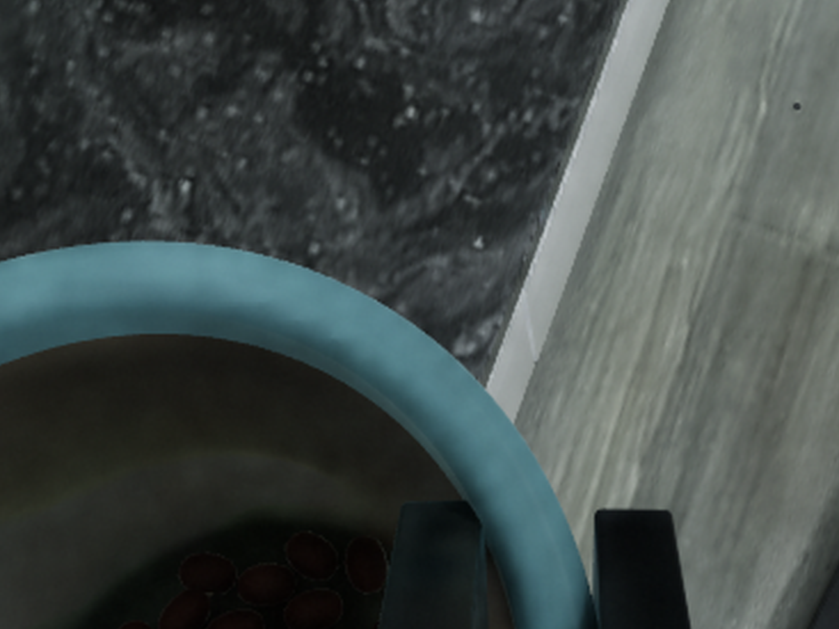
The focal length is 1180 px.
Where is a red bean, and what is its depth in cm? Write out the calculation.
Pixel: (266, 586)
Edge pixels: (178, 569), (294, 589)
Size in pixels = √((294 - 178)² + (589 - 569)²) = 118 px
Real size ≈ 1.7 cm
Depth = focal length × real size / size in pixels = 1180 × 1.7 / 118 = 17.0 cm
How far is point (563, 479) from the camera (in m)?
1.094
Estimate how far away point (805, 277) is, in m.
1.120
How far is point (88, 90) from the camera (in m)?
0.255
